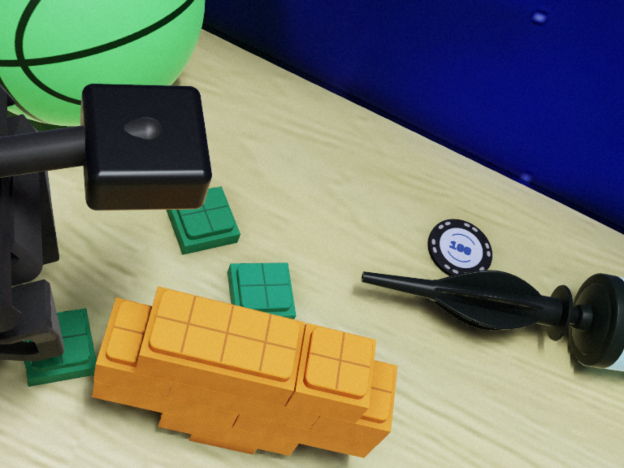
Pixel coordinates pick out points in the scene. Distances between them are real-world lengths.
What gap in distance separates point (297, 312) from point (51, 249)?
133 mm

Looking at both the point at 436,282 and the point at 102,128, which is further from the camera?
the point at 436,282

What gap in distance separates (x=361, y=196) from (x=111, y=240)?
148mm

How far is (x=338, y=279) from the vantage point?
1.643ft

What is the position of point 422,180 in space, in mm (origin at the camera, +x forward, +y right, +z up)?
(551, 67, 33)

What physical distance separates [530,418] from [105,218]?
0.252m

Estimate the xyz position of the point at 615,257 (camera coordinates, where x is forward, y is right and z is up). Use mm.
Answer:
(558, 189, -15)

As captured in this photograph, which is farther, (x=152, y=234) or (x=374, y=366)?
(x=152, y=234)

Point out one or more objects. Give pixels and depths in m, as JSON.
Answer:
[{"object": "light blue hand pump", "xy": [607, 303], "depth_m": 0.481}]

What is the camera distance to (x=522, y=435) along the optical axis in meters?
0.480

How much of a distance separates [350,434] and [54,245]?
16.0 centimetres

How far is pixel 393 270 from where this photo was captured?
513 mm

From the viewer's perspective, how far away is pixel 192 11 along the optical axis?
45.3cm

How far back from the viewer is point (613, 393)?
0.507m

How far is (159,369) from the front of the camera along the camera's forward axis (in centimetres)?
36.7

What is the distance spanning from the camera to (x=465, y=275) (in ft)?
1.583

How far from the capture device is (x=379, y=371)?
0.397m

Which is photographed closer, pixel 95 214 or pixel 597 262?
pixel 95 214
